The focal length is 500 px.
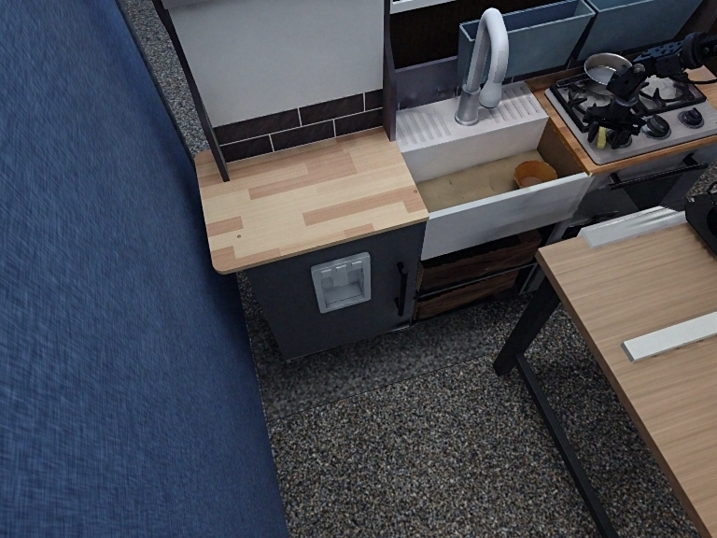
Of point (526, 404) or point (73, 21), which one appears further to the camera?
point (526, 404)

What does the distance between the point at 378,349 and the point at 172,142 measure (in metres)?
0.72

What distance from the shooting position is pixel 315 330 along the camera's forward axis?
3.852 feet

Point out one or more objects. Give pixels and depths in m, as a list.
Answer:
- tap spout (499, 59): 0.772 m
- fridge door (331, 302): 1.082 m
- silver metal pot (597, 66): 1.036 m
- knob (661, 126): 0.946 m

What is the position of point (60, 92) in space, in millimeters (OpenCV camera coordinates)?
(-281, -167, 467)

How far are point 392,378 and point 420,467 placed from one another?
0.23 metres

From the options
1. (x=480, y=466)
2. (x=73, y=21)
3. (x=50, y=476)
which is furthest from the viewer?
(x=480, y=466)

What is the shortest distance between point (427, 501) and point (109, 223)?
956 millimetres

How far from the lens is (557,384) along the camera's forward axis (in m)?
1.27

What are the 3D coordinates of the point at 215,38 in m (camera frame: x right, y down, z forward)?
(-0.219, -0.352, 0.759)

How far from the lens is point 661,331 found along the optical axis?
2.494 ft

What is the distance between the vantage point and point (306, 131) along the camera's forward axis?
3.172 ft

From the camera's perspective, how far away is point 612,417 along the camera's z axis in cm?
122.4

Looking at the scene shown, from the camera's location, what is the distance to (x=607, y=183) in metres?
1.04

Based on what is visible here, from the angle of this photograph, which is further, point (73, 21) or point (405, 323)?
point (405, 323)

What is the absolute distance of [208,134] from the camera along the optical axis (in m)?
0.85

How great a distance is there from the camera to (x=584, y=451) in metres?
1.19

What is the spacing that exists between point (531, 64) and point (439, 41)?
22.1 centimetres
